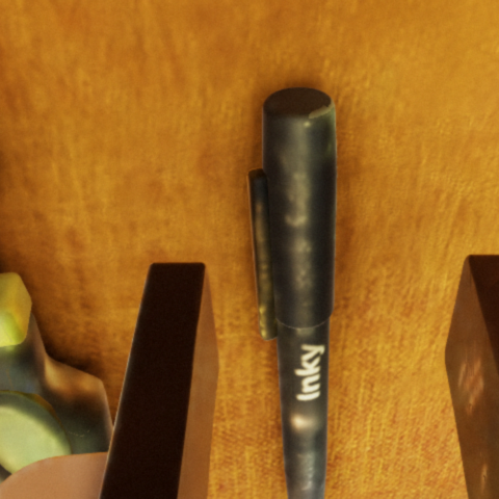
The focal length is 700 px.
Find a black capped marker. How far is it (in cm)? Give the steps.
Position in the image: (304, 277)
Endpoints: (249, 213), (335, 213)
Size in the image = 335 - 249 = 86 px
Real size ~ 1.7 cm
Distance from the camera = focal length * real size / size in the image = 700 * 1.7 / 86 = 13.8 cm
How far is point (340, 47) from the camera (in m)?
0.134
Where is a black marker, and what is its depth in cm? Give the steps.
Position in the image: (299, 385)
Endpoints: (280, 408), (328, 408)
Size in the image = 328 - 280 = 48 px
Real size ~ 1.2 cm
Distance from the camera = focal length * real size / size in the image = 700 * 1.2 / 48 = 17.5 cm
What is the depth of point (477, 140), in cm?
15.2
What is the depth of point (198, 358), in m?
0.078
